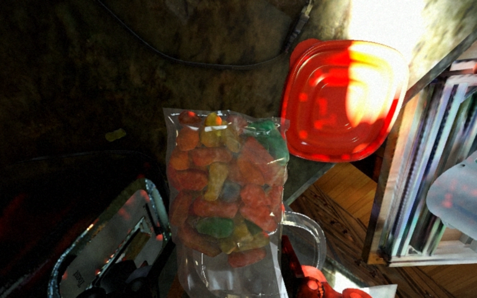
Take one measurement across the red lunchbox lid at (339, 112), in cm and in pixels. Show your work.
True span ≈ 15.8 cm
Edge pixels: (330, 161), (354, 39)
Span in the image = √((354 − 330)² + (161 − 39)²) = 124 px
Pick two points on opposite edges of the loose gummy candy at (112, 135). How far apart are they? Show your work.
True span ≈ 3.1 cm
Edge pixels: (105, 138), (125, 131)
Span in the image = √((125 − 105)² + (138 − 131)²) = 21 px
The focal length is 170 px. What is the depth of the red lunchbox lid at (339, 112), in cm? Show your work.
Distance = focal length × true span / span in the image = 170 × 15.8 / 124 = 21.7 cm
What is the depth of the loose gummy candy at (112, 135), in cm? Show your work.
Distance = focal length × true span / span in the image = 170 × 3.1 / 21 = 25.1 cm
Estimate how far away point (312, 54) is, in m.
0.211
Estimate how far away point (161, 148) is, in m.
0.259
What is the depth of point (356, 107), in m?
0.233
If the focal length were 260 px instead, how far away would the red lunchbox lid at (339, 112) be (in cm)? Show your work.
Distance = focal length × true span / span in the image = 260 × 15.8 / 124 = 33.1 cm
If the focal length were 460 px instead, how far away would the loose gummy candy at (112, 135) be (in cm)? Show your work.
Distance = focal length × true span / span in the image = 460 × 3.1 / 21 = 67.9 cm
